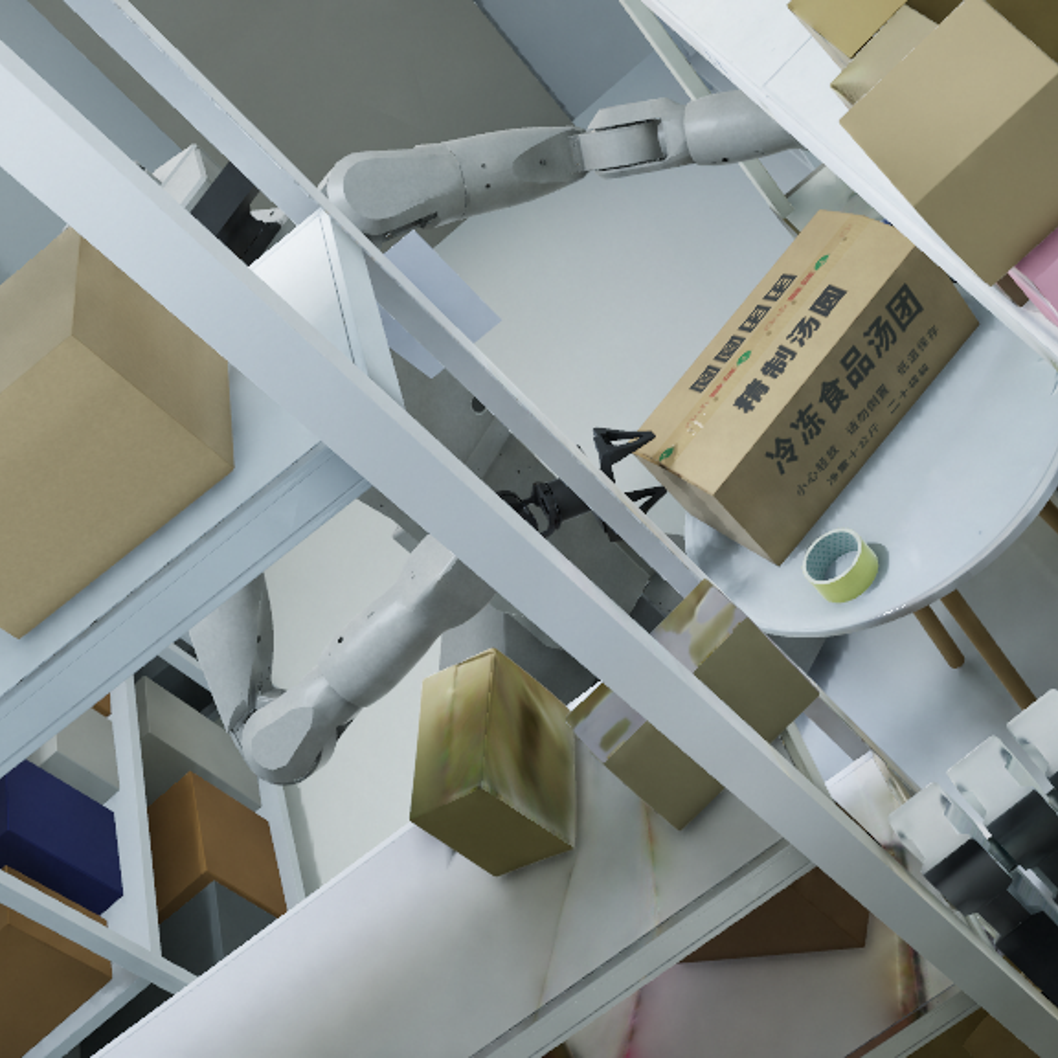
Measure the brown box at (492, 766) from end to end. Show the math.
True size ≈ 25.1 cm
Opposite edges: (492, 648), (492, 876)
Apparent size = 876 - 648 = 228 px
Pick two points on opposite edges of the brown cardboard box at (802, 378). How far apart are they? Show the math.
True size ≈ 28.2 cm
Opposite edges: (729, 318), (881, 443)
Apparent size = √((881 - 729)² + (443 - 318)²) = 197 px
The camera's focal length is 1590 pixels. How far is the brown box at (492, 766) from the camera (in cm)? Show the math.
Distance from the camera = focal length × true size / apparent size = 1590 × 25.1 / 228 = 175.0 cm
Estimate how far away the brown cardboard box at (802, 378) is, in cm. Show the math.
Distance from the camera = focal length × true size / apparent size = 1590 × 28.2 / 197 = 227.6 cm
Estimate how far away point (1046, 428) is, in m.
2.017
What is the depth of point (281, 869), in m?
3.209
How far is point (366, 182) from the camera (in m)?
2.234
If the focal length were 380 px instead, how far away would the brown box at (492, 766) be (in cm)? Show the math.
Distance from the camera = focal length × true size / apparent size = 380 × 25.1 / 228 = 41.8 cm
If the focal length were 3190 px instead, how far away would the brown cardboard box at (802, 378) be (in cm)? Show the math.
Distance from the camera = focal length × true size / apparent size = 3190 × 28.2 / 197 = 456.6 cm
